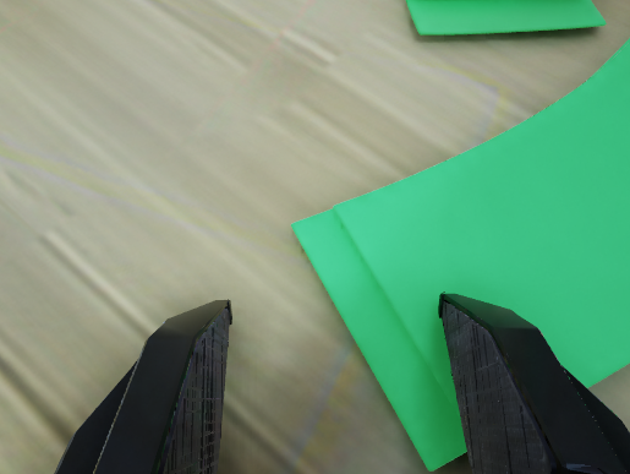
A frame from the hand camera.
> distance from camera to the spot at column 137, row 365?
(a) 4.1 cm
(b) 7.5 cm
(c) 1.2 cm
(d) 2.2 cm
(b)
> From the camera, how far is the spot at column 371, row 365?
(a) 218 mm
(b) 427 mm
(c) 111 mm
(c)
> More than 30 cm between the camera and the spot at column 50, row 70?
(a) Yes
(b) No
(b)
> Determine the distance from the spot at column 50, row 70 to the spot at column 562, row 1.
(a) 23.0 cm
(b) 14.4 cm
(b)
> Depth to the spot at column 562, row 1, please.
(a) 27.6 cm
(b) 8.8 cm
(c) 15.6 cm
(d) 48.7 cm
(c)
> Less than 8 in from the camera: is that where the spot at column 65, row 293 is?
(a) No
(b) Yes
(b)
